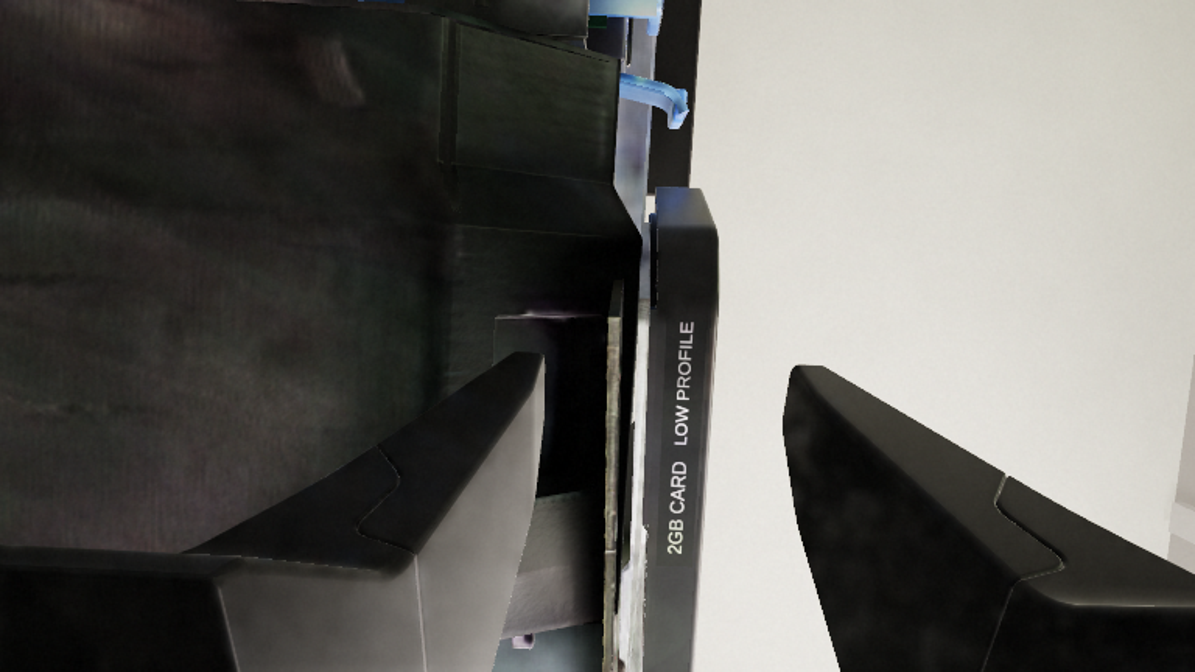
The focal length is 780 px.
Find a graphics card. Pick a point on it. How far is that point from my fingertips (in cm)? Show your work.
Where the fingertips would meet: pixel (665, 394), depth ≈ 10.8 cm
Graphics card: pixel (658, 514), depth ≈ 12.3 cm
Forward = object depth − fingertip depth = 12.3 − 10.8 = 1.5 cm
Right of the fingertips ≈ 0.0 cm
Down from the fingertips ≈ 2.0 cm
Straight-line distance = √(forward² + right² + down²) = √(1.5² + 0.0² + 2.0²) = 2.5 cm
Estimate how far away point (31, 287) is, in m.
0.108
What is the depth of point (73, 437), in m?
0.110
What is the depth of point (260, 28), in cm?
10.8
